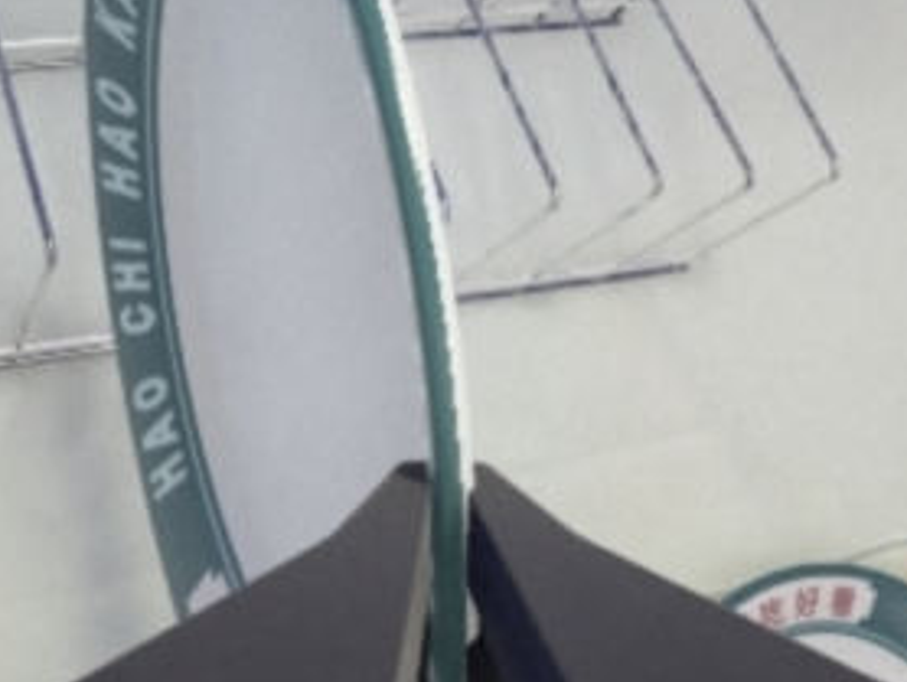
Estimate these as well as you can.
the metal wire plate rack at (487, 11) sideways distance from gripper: Right 0.027 m.
